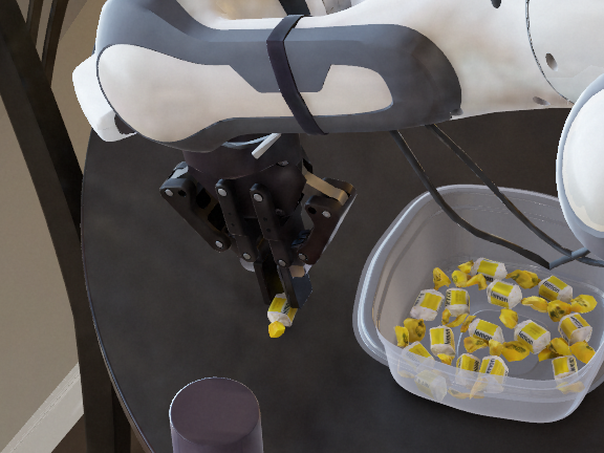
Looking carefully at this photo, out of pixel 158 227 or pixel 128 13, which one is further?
pixel 158 227

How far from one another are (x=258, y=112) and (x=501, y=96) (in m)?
0.150

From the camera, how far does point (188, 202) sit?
2.002 meters

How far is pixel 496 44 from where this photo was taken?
1602 mm

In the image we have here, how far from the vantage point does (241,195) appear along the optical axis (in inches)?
77.93

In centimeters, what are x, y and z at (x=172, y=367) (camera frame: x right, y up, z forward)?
(-8.4, -9.1, 204.8)

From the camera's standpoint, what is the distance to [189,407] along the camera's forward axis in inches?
37.02

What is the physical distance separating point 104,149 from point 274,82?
1.740 ft

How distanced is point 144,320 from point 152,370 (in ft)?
0.150

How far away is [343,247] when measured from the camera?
2.116m

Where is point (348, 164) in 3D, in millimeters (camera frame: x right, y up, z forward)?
(32, 43, 2172)

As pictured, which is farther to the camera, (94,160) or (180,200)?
(94,160)

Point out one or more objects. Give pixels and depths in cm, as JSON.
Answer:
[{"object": "wrapped sweet", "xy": [280, 305], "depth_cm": 202.8}]

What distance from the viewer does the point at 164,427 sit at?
201.2 cm

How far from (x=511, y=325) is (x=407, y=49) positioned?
0.456 meters

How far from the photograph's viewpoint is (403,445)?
1.990 meters

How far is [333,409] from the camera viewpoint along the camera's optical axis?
2015 millimetres

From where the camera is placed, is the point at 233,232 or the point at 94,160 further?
the point at 94,160
